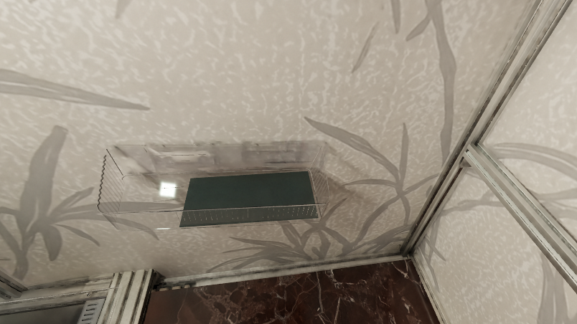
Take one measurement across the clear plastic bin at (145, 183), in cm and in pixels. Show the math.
Real span ≈ 35.9 cm
Edges: (98, 191), (327, 182)
Apparent span = √((327 - 98)² + (191 - 182)²) = 229 px
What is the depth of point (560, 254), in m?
0.369
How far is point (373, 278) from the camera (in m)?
0.737
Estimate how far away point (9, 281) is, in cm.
62.0
